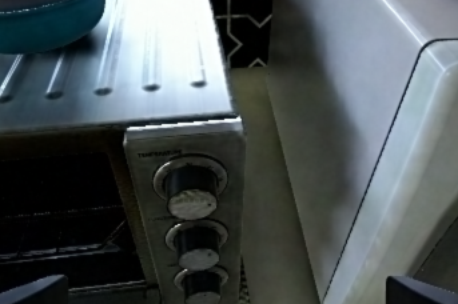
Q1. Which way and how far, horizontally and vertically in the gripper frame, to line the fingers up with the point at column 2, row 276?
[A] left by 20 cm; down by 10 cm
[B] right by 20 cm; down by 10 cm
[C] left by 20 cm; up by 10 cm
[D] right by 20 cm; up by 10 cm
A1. [A]

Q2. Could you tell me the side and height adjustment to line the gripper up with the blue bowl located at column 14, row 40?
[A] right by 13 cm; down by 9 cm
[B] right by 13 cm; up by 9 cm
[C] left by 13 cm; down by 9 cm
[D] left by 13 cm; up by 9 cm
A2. [D]

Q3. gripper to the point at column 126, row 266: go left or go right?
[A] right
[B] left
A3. [B]

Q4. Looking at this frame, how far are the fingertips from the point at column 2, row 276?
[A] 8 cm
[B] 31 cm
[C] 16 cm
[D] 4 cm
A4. [B]

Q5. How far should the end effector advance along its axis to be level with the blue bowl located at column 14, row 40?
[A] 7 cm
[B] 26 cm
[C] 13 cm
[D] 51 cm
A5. [C]

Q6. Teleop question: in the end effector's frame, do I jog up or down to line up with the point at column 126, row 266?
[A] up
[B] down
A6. [B]

